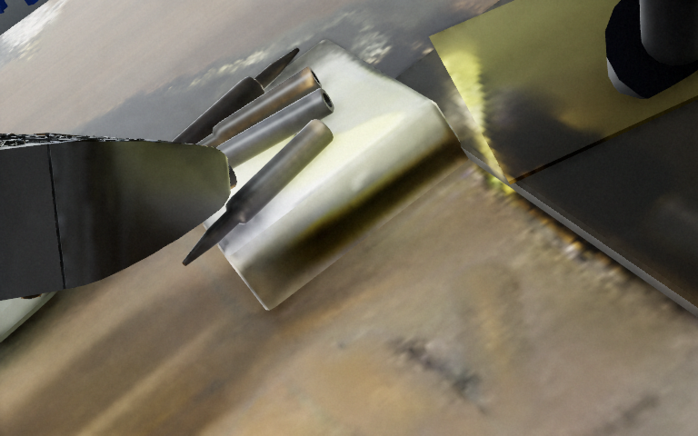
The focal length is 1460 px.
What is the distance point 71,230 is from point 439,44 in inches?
5.44

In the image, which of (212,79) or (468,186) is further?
(212,79)

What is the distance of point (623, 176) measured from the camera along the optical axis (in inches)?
10.51

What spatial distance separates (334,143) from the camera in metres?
0.327

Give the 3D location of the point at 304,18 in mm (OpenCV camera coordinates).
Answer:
(-14, -65, 477)

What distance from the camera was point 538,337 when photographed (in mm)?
249

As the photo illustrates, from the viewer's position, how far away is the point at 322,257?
1.041 feet

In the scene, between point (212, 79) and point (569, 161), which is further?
point (212, 79)

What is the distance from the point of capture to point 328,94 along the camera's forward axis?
14.01 inches

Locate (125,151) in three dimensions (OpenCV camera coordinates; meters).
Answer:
(-0.042, -0.012, 0.273)

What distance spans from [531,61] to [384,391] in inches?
3.94

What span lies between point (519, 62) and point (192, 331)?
0.316 feet

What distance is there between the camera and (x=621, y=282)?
0.248m

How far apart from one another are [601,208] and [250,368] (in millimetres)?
83

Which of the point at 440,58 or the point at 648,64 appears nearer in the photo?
the point at 648,64

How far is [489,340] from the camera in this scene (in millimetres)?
258

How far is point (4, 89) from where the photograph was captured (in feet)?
2.138

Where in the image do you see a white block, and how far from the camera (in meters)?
(329,213), 0.315 meters
